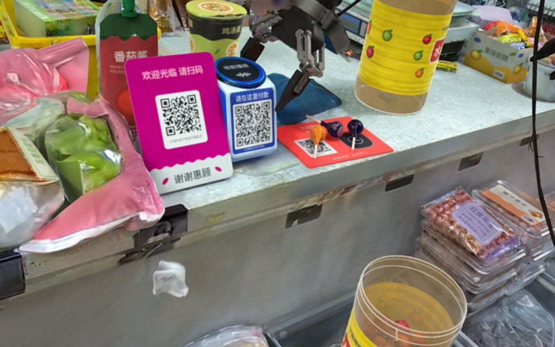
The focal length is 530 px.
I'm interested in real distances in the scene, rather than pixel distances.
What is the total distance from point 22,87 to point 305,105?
42.1 cm

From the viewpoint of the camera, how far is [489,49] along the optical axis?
1.16 m

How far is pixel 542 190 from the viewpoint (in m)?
1.28

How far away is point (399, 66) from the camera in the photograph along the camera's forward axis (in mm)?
880

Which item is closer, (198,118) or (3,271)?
(3,271)

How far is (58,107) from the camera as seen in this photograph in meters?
0.59

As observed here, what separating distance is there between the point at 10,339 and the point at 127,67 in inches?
13.05

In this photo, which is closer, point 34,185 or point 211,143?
point 34,185

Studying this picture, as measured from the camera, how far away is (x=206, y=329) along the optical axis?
0.79 m

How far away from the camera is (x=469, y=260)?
897 millimetres

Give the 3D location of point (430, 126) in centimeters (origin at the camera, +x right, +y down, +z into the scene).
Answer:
(26.2, -8.0, 90.9)

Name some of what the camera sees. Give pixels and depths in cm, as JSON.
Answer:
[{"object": "pink bag", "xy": [83, 223], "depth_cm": 54.4}, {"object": "magenta qr code sign", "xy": [184, 155], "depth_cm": 65.2}, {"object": "yellow lollipop jar", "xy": [400, 65], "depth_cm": 87.9}]

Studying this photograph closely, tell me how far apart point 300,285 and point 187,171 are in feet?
1.07

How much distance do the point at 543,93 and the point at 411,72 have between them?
0.38 meters

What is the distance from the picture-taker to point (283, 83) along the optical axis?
902 millimetres

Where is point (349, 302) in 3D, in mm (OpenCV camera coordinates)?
(130, 232, 958)

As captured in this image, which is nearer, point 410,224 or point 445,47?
point 410,224

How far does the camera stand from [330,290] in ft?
3.09
